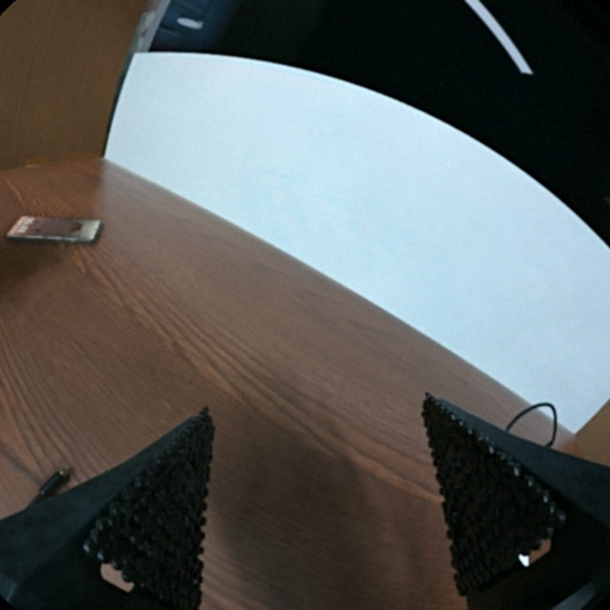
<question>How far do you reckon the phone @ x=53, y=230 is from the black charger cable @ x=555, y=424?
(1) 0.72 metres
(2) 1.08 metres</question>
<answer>1</answer>
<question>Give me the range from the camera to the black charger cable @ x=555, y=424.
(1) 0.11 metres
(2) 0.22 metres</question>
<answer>2</answer>
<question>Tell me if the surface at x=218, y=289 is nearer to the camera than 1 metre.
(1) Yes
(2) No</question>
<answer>1</answer>
